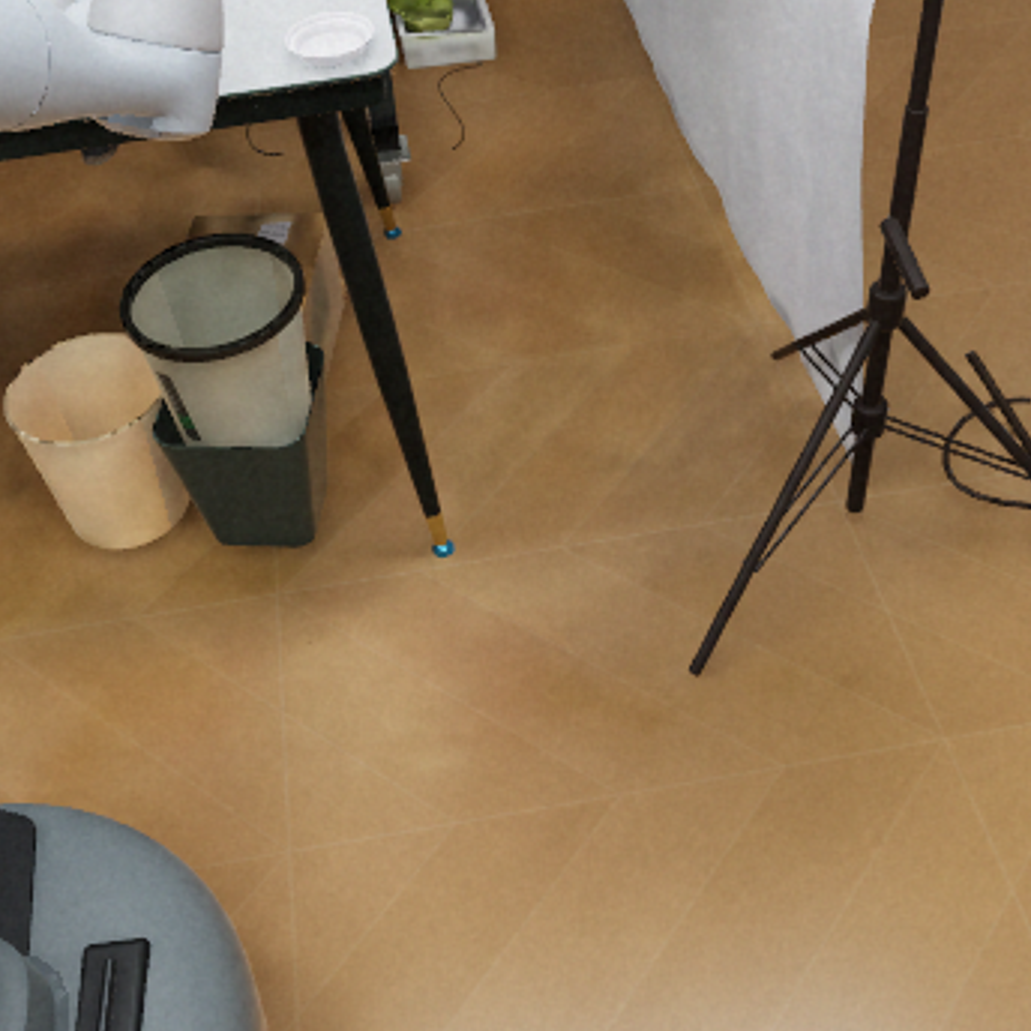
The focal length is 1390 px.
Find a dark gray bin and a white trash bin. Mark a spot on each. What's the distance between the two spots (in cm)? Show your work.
Dark gray bin: at (283, 496), depth ≈ 186.6 cm
White trash bin: at (268, 373), depth ≈ 173.3 cm
Offset in the image plane ≈ 16.0 cm
Depth offset = 186.6 - 173.3 = 13.3 cm
Distance = sqrt(offset in the image plane^2 + depth offset^2) = sqrt(16.0^2 + 13.3^2) = 20.8 cm
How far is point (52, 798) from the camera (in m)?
1.713
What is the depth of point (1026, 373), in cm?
209.5
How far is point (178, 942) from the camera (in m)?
1.283
